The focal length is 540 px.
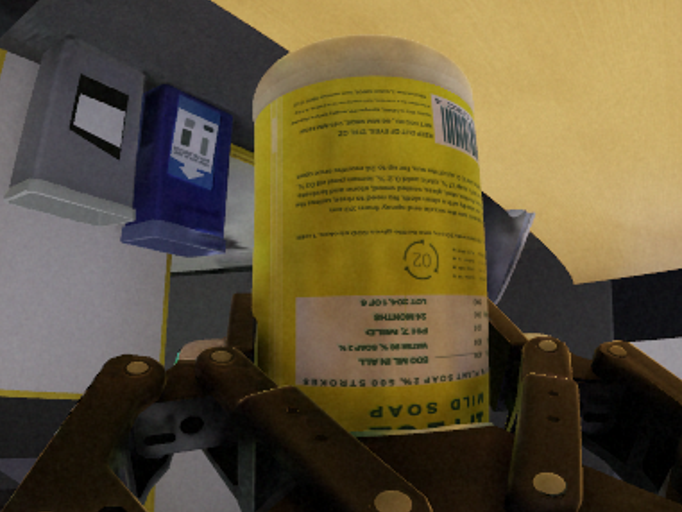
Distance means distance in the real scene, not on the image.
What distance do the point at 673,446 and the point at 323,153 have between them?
0.12 meters

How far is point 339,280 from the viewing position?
122 mm

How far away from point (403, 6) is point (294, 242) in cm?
25.8

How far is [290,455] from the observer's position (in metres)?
0.08

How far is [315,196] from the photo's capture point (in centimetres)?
12.7

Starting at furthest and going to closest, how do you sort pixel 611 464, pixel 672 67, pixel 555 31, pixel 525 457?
pixel 672 67 → pixel 555 31 → pixel 611 464 → pixel 525 457

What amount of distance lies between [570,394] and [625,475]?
1.56 inches

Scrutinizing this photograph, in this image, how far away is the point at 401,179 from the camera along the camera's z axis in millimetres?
125

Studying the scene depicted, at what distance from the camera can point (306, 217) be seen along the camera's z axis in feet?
0.42

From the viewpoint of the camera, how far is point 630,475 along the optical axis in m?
0.11

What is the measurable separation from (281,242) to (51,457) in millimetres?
75

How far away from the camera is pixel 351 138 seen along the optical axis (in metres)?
0.13

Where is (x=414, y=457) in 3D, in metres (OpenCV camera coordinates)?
(0.014, 0.036, 0.092)

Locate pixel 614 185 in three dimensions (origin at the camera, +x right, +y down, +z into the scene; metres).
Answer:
(0.393, -0.092, 0.694)

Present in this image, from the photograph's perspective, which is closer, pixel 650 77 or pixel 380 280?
pixel 380 280

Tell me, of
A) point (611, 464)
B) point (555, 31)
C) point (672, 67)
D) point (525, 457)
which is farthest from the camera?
point (672, 67)

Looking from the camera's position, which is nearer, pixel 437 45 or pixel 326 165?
pixel 326 165

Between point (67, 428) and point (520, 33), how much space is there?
372 millimetres

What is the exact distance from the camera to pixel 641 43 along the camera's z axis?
1.142 feet

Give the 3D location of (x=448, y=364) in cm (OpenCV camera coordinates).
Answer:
(2.5, 2.5, 12.3)

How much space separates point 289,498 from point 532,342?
0.252ft

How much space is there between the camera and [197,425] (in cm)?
11.2

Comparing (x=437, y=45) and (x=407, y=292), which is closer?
(x=407, y=292)
